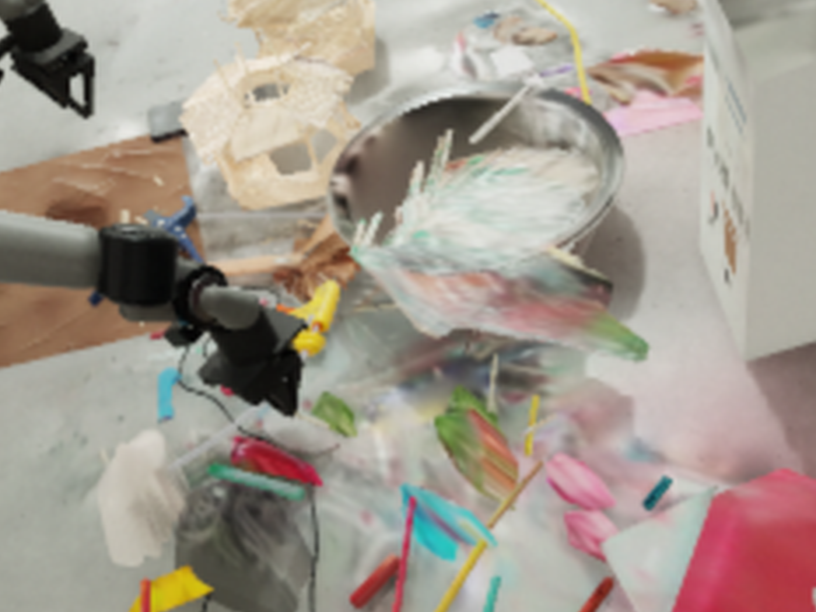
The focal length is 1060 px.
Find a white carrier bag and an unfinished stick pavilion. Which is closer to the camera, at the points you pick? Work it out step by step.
White carrier bag: pixel (775, 225), depth ≈ 97.2 cm
Unfinished stick pavilion: pixel (211, 134), depth ≈ 129.1 cm
Compare the depths: 97.2 < 129.1
Closer: white carrier bag
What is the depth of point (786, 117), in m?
0.88
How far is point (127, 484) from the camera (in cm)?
109.0
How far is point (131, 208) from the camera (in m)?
1.40
